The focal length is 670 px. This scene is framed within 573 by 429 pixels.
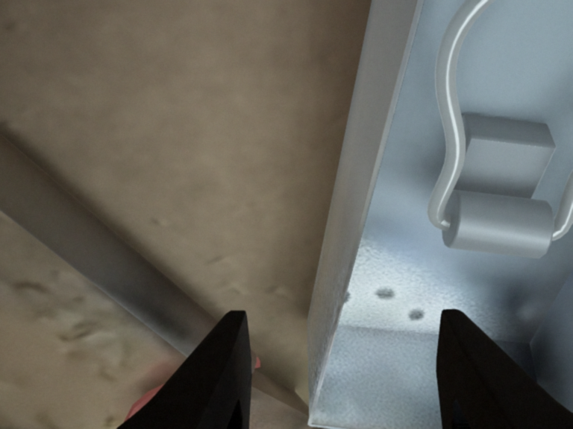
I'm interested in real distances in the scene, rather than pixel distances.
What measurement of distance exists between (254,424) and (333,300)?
104 mm

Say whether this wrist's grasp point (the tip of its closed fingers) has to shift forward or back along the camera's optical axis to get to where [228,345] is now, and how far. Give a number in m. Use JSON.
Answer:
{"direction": "back", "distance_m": 0.019}

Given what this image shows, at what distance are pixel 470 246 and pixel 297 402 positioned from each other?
133 millimetres

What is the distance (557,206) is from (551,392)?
77 mm

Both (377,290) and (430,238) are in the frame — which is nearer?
(430,238)

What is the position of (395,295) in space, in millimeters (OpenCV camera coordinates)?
(45, 33, 276)

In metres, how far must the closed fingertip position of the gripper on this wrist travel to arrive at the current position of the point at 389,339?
0.178

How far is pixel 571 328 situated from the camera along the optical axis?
0.839 ft

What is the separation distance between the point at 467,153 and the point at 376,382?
10.8cm

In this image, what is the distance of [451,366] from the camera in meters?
0.102

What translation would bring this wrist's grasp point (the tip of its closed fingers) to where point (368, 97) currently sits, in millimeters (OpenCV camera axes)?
(13, -53, 71)

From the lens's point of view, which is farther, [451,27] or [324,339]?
[324,339]

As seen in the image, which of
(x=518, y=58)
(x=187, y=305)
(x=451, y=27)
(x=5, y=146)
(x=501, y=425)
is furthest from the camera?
(x=187, y=305)

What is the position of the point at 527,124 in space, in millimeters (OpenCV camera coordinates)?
(76, -29, 213)

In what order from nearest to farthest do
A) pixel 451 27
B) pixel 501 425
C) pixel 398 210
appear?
pixel 501 425 < pixel 451 27 < pixel 398 210

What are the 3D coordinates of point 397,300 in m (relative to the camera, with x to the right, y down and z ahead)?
(0.046, 0.036, 0.278)

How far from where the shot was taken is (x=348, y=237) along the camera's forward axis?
200mm

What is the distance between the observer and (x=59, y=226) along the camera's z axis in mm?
234

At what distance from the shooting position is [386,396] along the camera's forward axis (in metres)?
0.266

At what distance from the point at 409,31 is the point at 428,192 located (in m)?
0.103

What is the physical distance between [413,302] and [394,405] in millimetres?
43

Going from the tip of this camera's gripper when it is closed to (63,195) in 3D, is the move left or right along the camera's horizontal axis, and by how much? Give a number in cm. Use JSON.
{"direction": "left", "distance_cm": 8.8}

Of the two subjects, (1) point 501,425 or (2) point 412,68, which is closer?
(1) point 501,425

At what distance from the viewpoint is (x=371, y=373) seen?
0.898 ft

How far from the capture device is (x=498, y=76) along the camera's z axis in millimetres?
206

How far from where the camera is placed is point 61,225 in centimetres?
23.4

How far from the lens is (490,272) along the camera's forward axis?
10.42 inches
